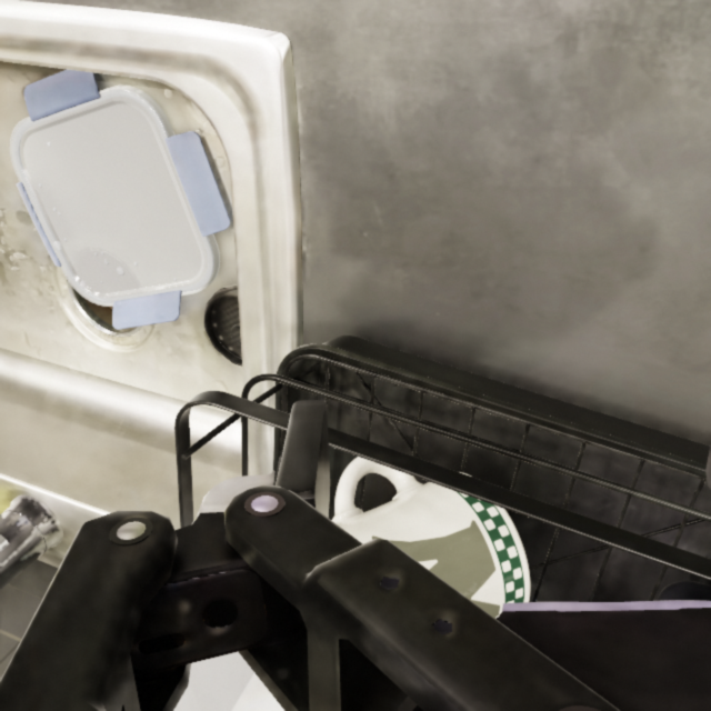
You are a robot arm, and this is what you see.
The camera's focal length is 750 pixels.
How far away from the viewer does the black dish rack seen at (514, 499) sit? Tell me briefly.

The depth is 11.7in.

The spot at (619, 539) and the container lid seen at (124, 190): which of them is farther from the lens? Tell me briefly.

The container lid seen at (124, 190) is further away.

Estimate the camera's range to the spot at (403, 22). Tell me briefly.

I'd estimate 13.7in.

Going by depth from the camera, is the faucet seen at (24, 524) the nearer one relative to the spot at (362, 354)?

nope

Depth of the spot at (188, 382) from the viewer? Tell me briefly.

Depth: 27.9in.

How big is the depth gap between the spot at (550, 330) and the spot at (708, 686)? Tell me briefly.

Estimated 12.2in.

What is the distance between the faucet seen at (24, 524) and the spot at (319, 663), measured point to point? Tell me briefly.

Roughly 24.9in.

